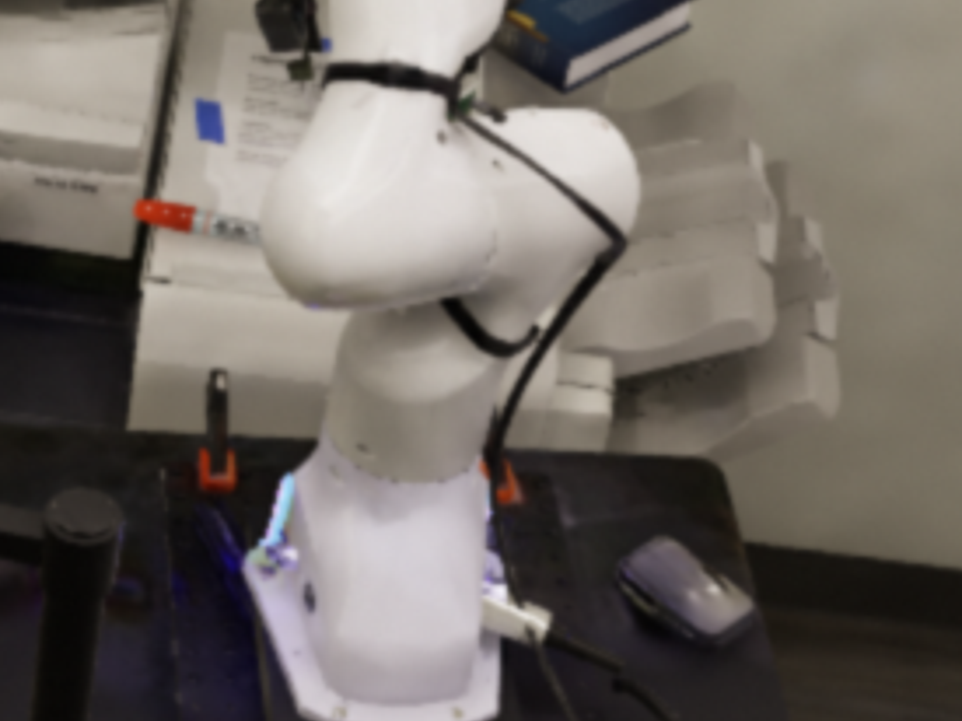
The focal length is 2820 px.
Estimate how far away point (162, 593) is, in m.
2.03
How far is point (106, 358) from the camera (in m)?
2.46
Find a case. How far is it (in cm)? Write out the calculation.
Position in the image: (694, 596)
Edges: (629, 554), (737, 635)
Size in the image = sqrt((737 - 629)^2 + (635 - 554)^2) = 135 px
True size ≈ 10.0 cm
Distance = focal length * true size / size in the image = 2820 * 10.0 / 135 = 208.9 cm
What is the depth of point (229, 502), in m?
2.09
